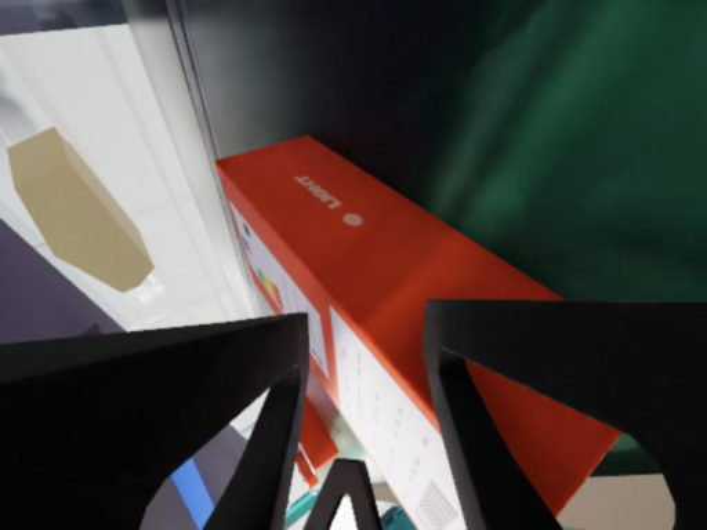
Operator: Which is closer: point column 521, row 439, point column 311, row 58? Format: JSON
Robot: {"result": "point column 521, row 439"}
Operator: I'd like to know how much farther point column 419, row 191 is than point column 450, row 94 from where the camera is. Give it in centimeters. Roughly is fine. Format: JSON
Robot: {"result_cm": 3}
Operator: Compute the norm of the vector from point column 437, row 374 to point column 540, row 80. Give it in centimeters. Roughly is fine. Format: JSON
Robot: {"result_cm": 7}
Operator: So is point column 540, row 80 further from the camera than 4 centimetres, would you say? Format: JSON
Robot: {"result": true}
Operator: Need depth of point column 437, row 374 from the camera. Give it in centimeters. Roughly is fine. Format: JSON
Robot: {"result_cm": 7}
